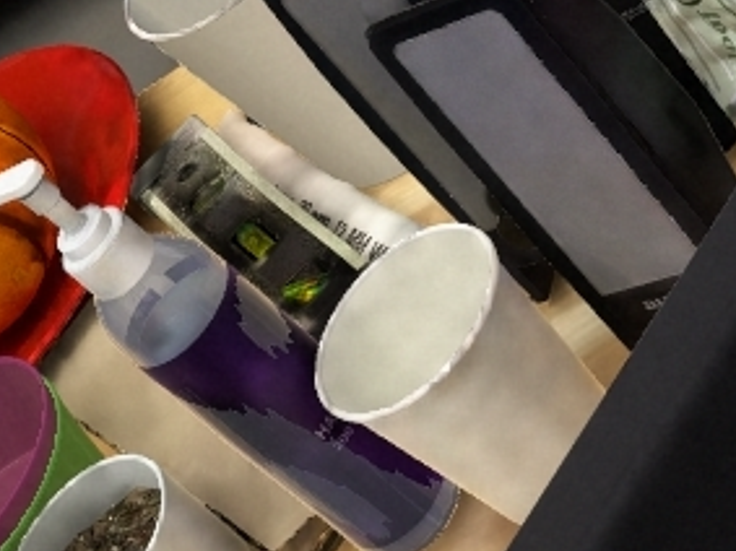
Input: Which of these two is further from the camera: the white paper cup at pixel x=482, y=409, the surface at x=321, y=222?
Output: The surface at x=321, y=222 sits farther back.
Input: distance camera the pump bottle at pixel x=191, y=300
Output: I'd say 109.2 cm.
Input: What's the depth to the black framed panel at pixel x=620, y=146?
Output: Somewhere near 105.9 cm.
Input: From the camera, how far is the surface at x=394, y=445?
Output: About 114.8 cm.
